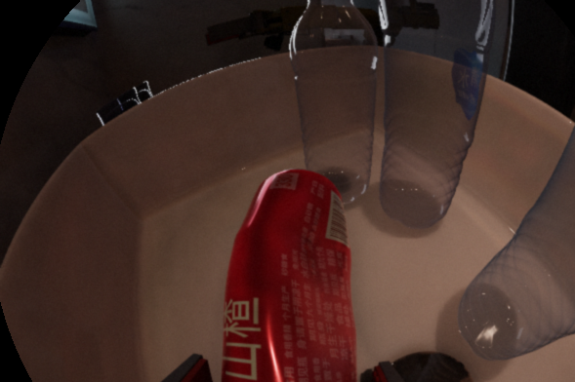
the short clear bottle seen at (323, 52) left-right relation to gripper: right
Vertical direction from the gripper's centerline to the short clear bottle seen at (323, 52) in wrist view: up
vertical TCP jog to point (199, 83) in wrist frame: 21 cm up
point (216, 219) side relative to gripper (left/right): left
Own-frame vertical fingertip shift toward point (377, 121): up
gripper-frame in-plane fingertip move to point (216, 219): 8 cm left, 7 cm up
